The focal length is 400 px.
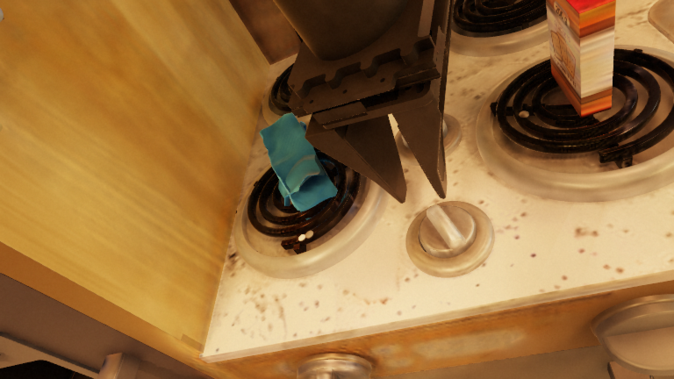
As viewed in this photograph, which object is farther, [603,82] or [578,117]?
[578,117]

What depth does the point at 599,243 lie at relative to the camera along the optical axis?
8.35 inches

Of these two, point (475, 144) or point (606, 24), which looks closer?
point (606, 24)

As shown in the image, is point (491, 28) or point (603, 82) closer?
point (603, 82)

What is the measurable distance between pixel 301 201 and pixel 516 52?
0.730ft

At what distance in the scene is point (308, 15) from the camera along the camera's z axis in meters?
0.179

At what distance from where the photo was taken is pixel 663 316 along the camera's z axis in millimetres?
211

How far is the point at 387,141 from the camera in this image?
25.0 cm

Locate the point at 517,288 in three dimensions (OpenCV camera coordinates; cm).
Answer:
(9.7, 5.3, 21.6)

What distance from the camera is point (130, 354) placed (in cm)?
28.1

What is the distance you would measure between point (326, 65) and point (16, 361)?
300 mm

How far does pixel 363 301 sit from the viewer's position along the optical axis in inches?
9.85

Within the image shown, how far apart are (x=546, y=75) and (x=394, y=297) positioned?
187mm

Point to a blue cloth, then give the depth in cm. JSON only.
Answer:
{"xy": [288, 138], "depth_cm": 32.6}

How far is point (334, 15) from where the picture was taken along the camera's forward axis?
0.177 meters

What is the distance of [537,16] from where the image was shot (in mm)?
333

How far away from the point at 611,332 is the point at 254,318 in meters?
0.218

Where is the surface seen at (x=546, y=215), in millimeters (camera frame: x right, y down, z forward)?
(122, 15, 235)

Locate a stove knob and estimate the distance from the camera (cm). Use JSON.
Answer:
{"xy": [449, 231], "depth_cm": 23.3}
